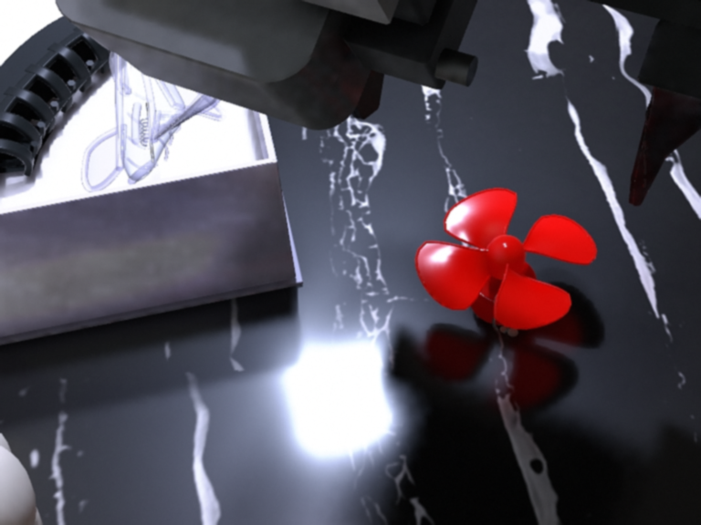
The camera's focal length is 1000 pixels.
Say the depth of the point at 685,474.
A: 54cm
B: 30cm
B
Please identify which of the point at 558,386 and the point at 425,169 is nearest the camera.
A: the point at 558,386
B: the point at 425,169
A
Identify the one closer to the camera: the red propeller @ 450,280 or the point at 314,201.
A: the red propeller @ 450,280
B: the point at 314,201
A
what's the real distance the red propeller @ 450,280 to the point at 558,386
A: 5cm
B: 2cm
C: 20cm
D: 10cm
A
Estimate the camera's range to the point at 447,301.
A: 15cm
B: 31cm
B
